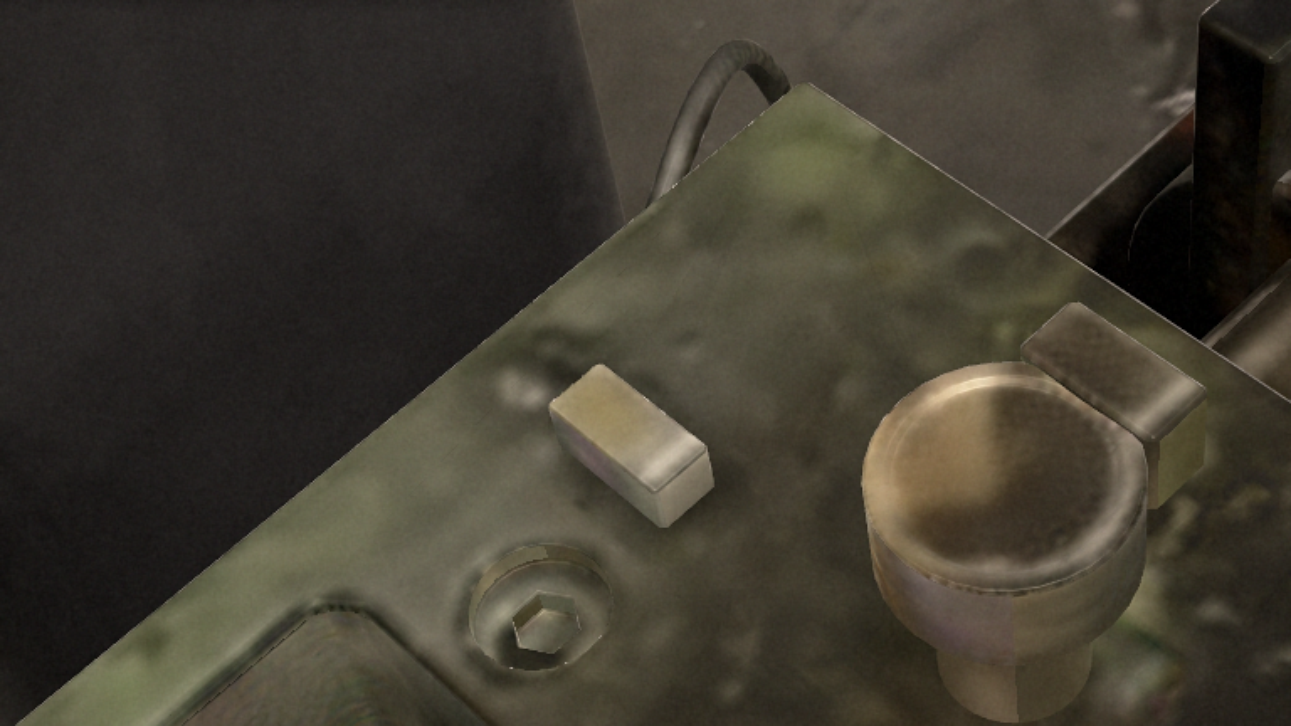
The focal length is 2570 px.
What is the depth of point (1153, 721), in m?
0.275
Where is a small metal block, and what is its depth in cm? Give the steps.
Position in the image: (624, 449)
Edges: (565, 390), (699, 500)
Size in pixels = √((699 − 565)² + (500 − 390)²) = 173 px
Actual size ≈ 2.0 cm
Depth = focal length × actual size / size in pixels = 2570 × 2.0 / 173 = 29.7 cm
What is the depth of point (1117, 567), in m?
0.251
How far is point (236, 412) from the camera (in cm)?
49.9
